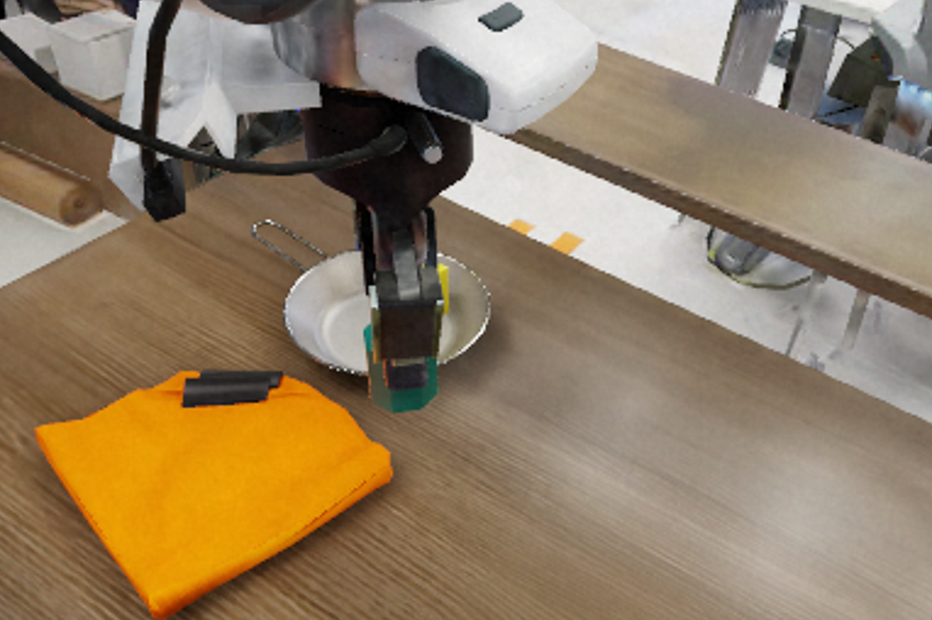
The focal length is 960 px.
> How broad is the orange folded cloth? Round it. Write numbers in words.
Fourteen centimetres.
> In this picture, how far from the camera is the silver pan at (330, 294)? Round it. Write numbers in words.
Sixty-seven centimetres.
